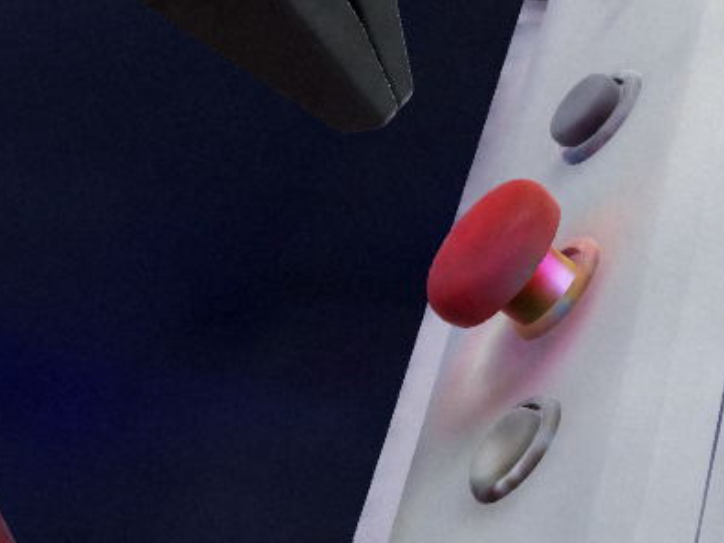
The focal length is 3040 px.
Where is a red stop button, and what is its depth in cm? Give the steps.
Position in the image: (473, 255)
Opposite edges: (445, 322), (560, 207)
Span in pixels = √((560 - 445)² + (322 - 207)²) = 163 px
True span ≈ 2.7 cm
Depth = focal length × true span / span in pixels = 3040 × 2.7 / 163 = 50.4 cm
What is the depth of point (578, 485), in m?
0.457
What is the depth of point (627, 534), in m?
0.438
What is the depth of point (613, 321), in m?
0.484
